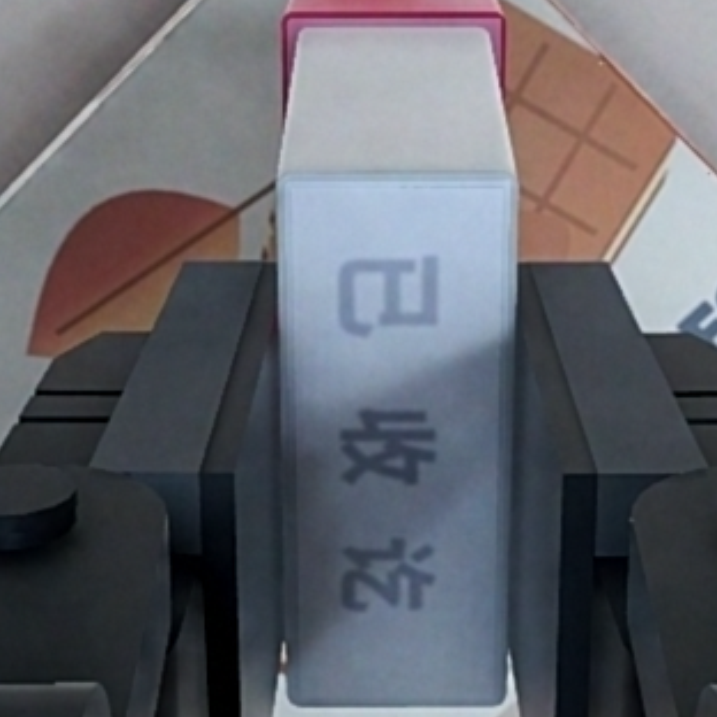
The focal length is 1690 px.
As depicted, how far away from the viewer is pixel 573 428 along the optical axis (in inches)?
3.15

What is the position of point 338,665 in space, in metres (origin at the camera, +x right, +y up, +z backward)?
(-0.001, -0.018, -0.102)

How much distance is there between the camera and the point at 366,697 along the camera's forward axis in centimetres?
10.3

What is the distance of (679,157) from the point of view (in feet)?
0.604

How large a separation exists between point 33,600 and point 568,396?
0.105 ft

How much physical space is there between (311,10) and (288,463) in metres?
0.048

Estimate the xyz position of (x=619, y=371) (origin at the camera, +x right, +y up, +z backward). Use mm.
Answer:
(13, -1, -87)

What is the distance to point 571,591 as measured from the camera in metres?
0.077

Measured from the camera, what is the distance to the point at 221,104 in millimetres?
183

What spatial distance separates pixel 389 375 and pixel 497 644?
1.8cm

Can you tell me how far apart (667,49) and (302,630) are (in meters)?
0.154

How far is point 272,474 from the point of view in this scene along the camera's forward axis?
3.78 inches

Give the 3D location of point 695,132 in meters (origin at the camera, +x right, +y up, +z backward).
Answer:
(0.048, 0.032, -0.239)

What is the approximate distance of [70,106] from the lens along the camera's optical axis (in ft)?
0.783

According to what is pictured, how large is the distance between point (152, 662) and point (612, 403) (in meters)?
0.030

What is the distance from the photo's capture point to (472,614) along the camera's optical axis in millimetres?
101

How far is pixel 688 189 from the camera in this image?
0.185 metres
